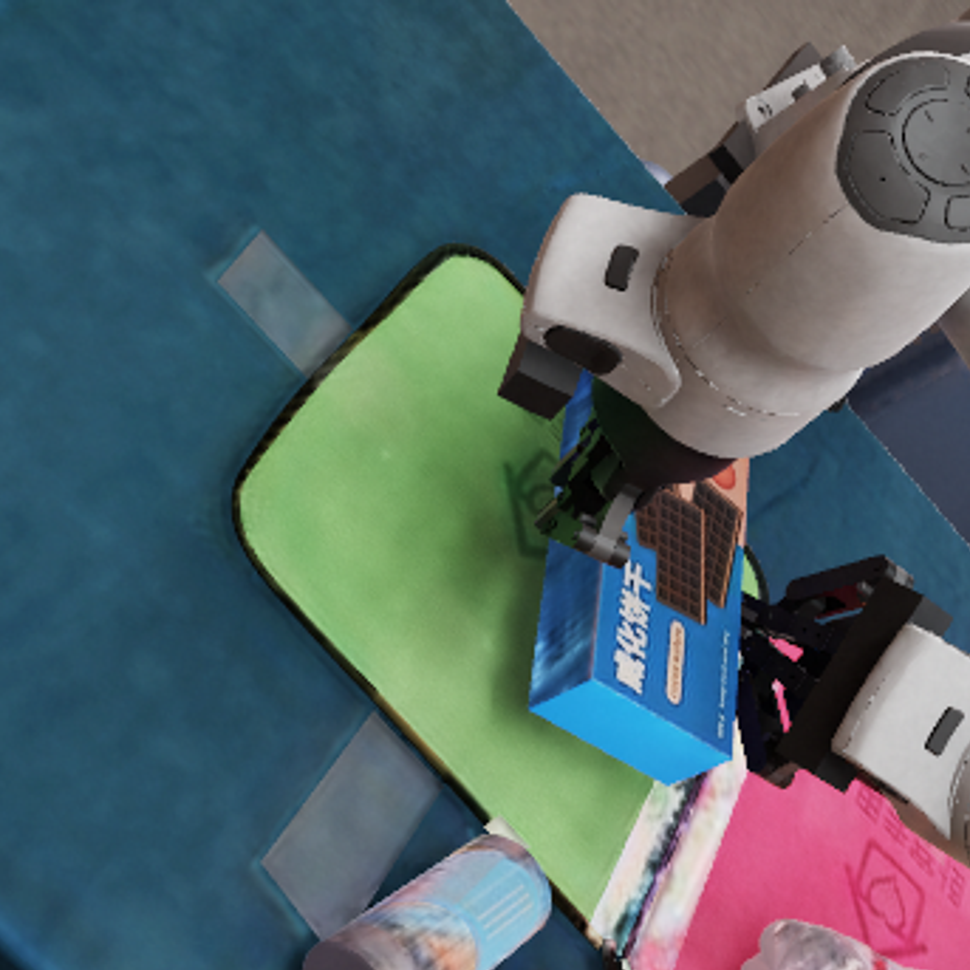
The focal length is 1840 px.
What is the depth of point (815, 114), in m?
0.629
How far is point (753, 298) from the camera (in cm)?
65.9
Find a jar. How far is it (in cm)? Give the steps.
Position in the image: (482, 914)
Edge pixels: (430, 869), (499, 964)
Apparent size = sqrt((499 - 430)**2 + (964 - 869)**2) = 117 px
Actual size ~ 5.1 cm
Depth = focal length * actual size / apparent size = 1840 * 5.1 / 117 = 80.2 cm
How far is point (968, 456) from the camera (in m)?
1.441
